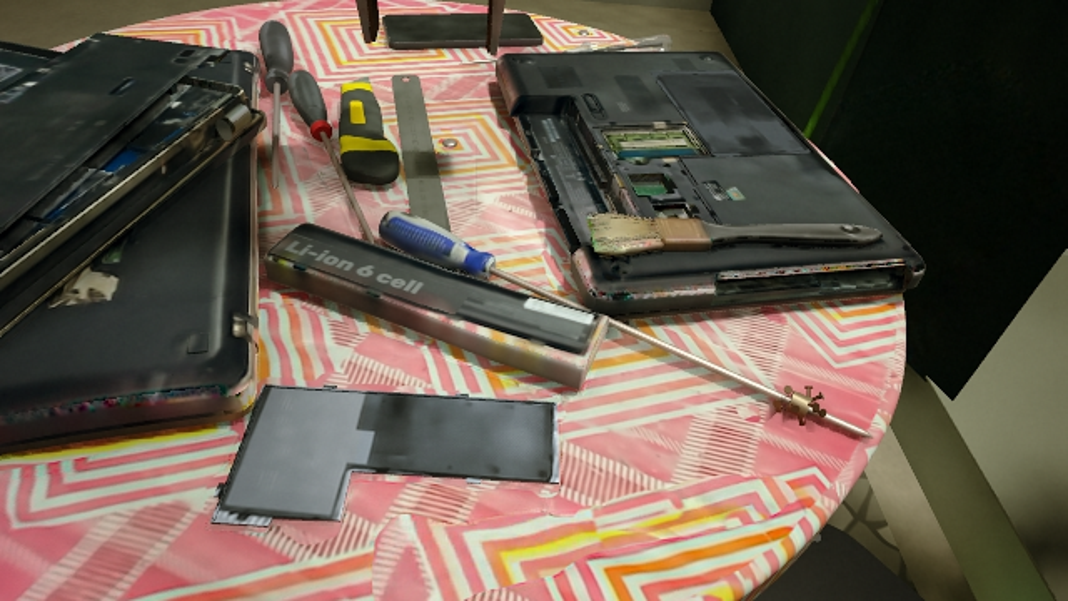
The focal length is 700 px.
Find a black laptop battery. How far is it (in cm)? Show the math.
Pixel: (511, 331)
Edge pixels: (272, 246), (595, 354)
Size in the image = √((595 − 272)² + (354 − 246)²) = 341 px
True size ≈ 20.5 cm
Depth = focal length × true size / size in the image = 700 × 20.5 / 341 = 42.1 cm
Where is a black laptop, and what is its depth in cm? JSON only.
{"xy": [162, 308], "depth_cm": 36.9}
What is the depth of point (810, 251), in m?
0.450
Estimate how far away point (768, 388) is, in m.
0.392
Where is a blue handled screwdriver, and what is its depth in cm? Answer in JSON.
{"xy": [429, 247], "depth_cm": 44.2}
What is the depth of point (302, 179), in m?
0.520
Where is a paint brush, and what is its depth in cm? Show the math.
Pixel: (618, 236)
Edge pixels: (591, 233), (857, 246)
Size in the image = √((857 − 591)² + (246 − 233)²) = 266 px
True size ≈ 17.4 cm
Depth = focal length × true size / size in the image = 700 × 17.4 / 266 = 45.8 cm
